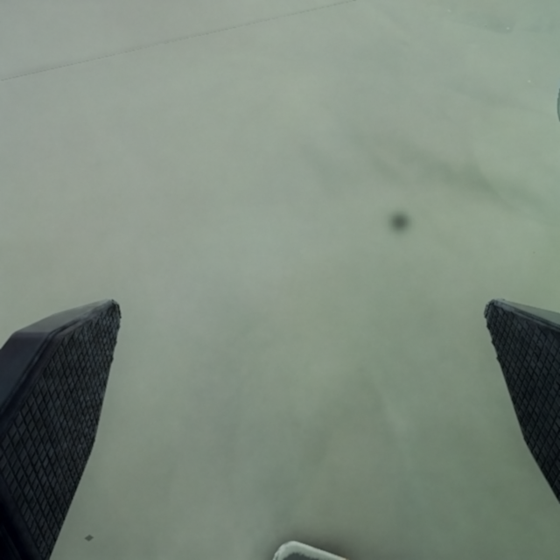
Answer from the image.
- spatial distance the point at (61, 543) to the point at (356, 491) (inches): 3.1
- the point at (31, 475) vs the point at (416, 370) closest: point at (31, 475)
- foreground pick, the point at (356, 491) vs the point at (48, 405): point at (48, 405)
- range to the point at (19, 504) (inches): 2.4
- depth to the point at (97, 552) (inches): 4.6
